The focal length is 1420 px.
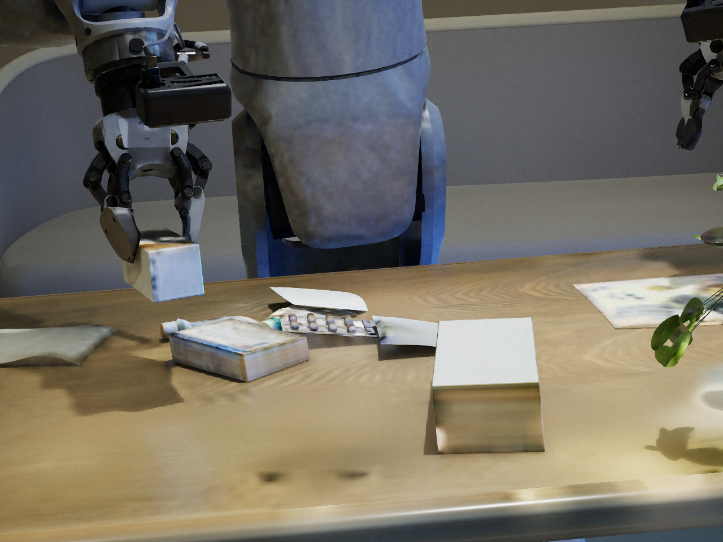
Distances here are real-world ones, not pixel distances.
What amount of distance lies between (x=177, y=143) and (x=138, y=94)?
96 millimetres

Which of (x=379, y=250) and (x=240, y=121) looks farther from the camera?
(x=379, y=250)

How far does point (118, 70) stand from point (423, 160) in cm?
53.2

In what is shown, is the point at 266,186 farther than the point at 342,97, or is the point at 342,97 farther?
the point at 266,186

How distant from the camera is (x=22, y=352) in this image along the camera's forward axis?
1.282 meters

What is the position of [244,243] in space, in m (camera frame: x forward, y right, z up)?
(1.660, -0.136, 0.032)

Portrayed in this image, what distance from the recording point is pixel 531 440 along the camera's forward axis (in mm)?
1003

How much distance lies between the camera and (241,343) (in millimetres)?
1231

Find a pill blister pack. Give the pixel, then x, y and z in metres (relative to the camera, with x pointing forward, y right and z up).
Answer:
(312, 328), at (1.272, -0.044, -0.051)

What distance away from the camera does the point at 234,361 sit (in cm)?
119.4

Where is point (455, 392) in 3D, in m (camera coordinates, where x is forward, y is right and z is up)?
(1.000, 0.066, -0.086)

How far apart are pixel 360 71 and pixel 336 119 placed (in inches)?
2.26

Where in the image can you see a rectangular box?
(162, 253)

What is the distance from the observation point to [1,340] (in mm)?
1338

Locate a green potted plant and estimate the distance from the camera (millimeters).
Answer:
[681,339], 981 millimeters

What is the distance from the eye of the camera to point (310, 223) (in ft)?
5.174

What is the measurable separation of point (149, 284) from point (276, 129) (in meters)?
0.457

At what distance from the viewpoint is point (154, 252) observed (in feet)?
3.615

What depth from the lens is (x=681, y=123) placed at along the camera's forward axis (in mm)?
1314

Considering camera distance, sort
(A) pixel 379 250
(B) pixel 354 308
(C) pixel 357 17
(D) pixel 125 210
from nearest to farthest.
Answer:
(D) pixel 125 210, (B) pixel 354 308, (C) pixel 357 17, (A) pixel 379 250

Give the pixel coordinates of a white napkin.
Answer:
(56, 341)

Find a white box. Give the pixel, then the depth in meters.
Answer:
(474,409), 1.001 meters
